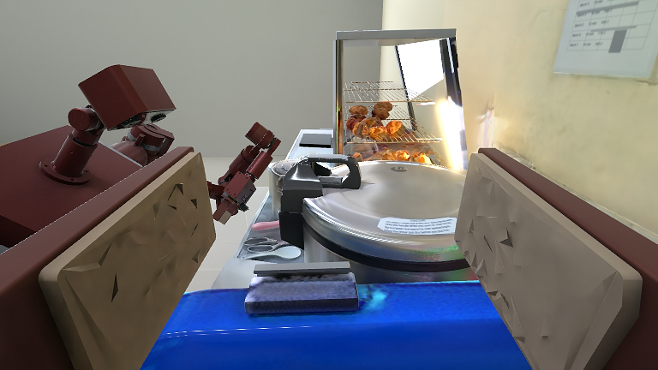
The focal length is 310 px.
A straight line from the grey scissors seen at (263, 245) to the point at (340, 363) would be 92.1 centimeters long.
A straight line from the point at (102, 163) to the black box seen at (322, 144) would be 151.8 centimeters long.
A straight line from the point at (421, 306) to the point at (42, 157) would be 65.1 centimeters long.
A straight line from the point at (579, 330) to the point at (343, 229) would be 42.9 centimeters long.
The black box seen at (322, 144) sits 204.8 centimeters from the camera.
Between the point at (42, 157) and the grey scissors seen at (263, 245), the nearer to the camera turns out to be the point at (42, 157).
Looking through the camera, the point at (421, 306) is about 10.9 centimeters away.
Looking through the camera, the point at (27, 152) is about 50.1 centimeters away.
